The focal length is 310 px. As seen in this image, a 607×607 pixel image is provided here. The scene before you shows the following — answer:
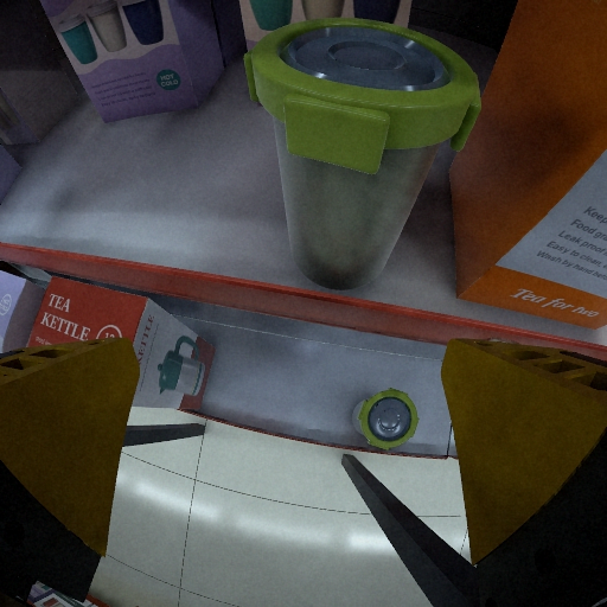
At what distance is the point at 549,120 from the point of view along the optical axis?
0.257 feet

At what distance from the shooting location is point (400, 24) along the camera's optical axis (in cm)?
14.7

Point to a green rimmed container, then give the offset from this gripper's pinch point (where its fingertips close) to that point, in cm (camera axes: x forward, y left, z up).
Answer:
[385, 129], offset (-2.6, -2.4, 5.4)

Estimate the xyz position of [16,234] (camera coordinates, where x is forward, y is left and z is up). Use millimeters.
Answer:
(211, 294, 71)

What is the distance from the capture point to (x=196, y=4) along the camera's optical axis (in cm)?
17.2

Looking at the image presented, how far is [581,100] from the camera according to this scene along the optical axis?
0.057 m

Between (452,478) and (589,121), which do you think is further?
(452,478)

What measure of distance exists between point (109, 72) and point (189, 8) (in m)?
0.098

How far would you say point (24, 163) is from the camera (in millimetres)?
254

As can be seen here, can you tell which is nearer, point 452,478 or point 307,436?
point 307,436

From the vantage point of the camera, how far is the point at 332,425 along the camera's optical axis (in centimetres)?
46.2

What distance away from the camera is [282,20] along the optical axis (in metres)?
0.159

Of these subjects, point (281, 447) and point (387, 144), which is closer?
point (387, 144)

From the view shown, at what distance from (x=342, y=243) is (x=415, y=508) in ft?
4.366

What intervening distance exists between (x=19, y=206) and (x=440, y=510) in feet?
5.069

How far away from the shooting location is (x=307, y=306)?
0.177 meters

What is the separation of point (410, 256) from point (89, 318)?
311mm

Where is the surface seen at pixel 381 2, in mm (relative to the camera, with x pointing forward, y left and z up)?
(134, -53, 207)
